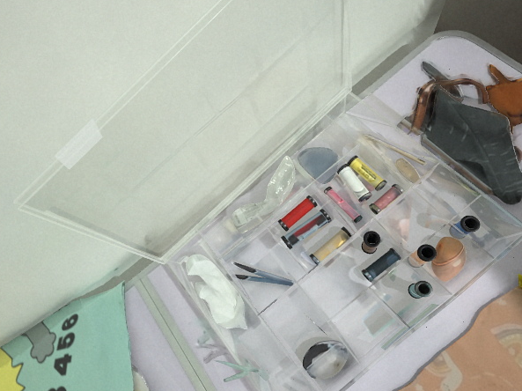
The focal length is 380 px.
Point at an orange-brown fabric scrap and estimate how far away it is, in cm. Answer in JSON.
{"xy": [505, 97], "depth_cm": 49.5}
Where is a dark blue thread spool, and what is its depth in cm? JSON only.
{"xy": [383, 263], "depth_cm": 45.9}
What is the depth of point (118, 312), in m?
0.541
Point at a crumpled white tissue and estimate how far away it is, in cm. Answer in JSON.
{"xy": [223, 310], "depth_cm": 47.0}
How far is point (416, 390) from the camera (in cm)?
41.9
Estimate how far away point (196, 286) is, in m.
0.494
